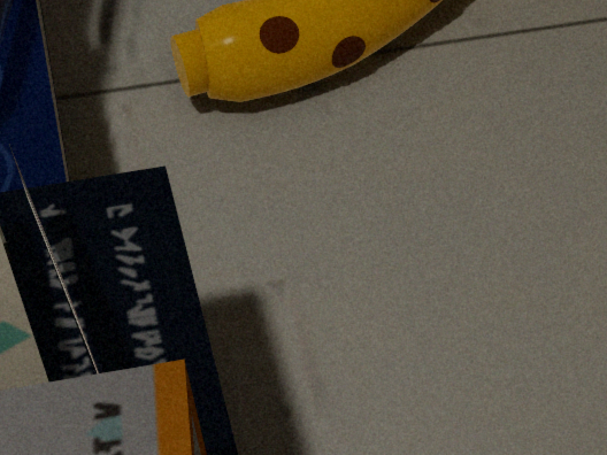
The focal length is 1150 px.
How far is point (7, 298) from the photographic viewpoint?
10.93 inches

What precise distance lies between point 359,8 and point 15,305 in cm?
25.3

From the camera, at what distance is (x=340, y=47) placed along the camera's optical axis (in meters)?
0.484

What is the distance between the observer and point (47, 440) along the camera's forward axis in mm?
217

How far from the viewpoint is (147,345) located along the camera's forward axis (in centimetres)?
30.0

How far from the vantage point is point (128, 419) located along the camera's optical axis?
0.718 feet

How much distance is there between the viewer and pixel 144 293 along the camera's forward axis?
0.311 meters

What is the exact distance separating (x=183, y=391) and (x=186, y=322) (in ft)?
0.270

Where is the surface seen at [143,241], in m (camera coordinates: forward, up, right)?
(0.323, -0.004, -0.045)

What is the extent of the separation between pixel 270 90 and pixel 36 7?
0.104 m

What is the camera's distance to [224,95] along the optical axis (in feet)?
1.592

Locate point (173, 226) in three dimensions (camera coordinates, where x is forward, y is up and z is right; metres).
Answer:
(0.326, 0.000, -0.037)

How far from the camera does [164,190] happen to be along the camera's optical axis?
0.336 meters

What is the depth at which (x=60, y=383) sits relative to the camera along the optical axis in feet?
0.738

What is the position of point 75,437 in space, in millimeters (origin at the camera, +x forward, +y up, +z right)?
(217, -40, -44)
